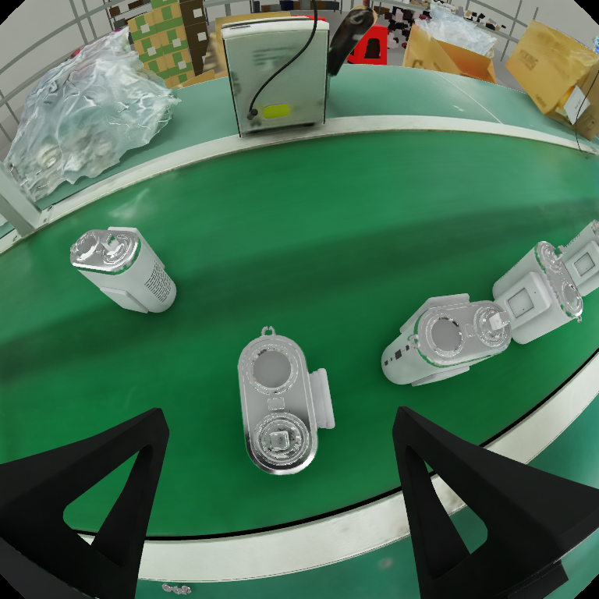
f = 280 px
Tell me the distance from the viewpoint to the point at [521, 264]. Use mm. Digits only.
=> 196
Depth of the point at [125, 234] from the viewer (mm)? Digits only.
=> 179
Distance from camera to the point at [532, 264]: does it exceed 370 mm?
=> no
From the point at [125, 234], how far is the point at [521, 264] (mm)? Digits only.
=> 332
Compute the depth of the point at [535, 256] in camera coordinates. Use mm. Digits only.
=> 176
If I'm looking through this camera, how far away is the point at [154, 473] (mm)? Digits only.
=> 79
Give me the depth of the point at [120, 430]. Use mm. Digits only.
=> 67
Need depth of the point at [496, 320] from the camera. Use mm. Digits only.
=> 137
